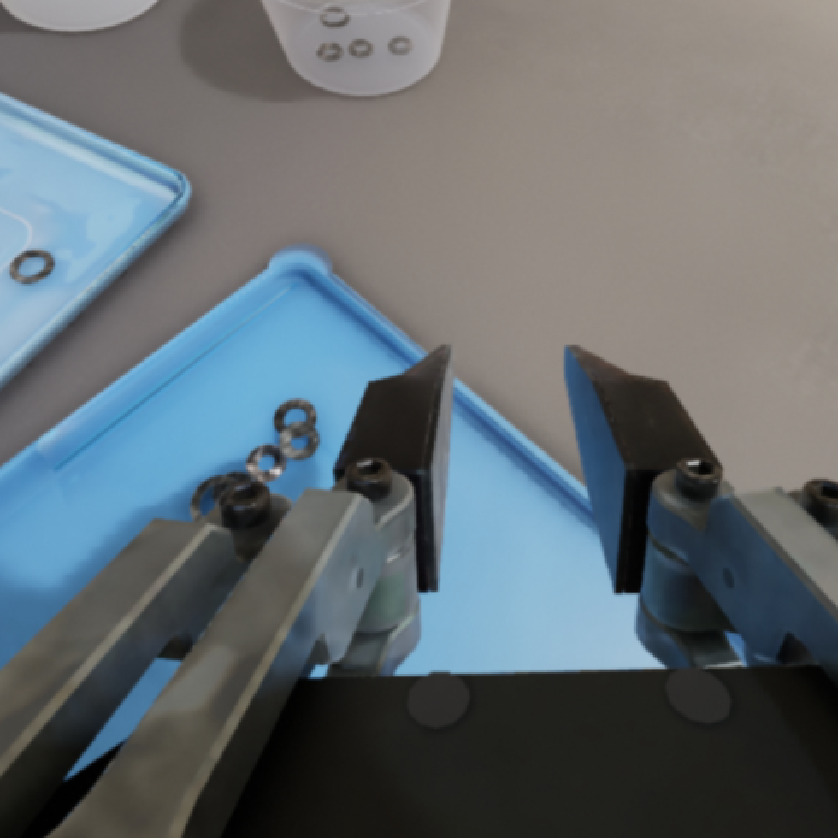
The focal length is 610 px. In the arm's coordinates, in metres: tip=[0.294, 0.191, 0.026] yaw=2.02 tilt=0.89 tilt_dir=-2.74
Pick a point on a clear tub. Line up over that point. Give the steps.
Clear tub: at (373, 26)
Going straight down, the gripper lands at: (481, 488)
Gap right in the picture ≈ -0.053 m
Gap up in the picture ≈ 0.208 m
Picture right, in the arm's axes = (cos(yaw), sin(yaw)) = (cos(2.02), sin(2.02)) = (-0.434, 0.901)
Picture up, in the arm's axes = (-sin(yaw), cos(yaw)) = (-0.901, -0.434)
Move = gap right × picture right + gap up × picture up = -0.053 × (-0.434, 0.901) + 0.208 × (-0.901, -0.434) = (-0.164, -0.138) m
Target = tip + move = (0.294, 0.191) + (-0.164, -0.138) = (0.130, 0.053) m
Length of the move = √((-0.164)² + (-0.138)²) = 0.214 m
Already lined up (within 0.02 m)? 0.214 ≥ 0.02, so no
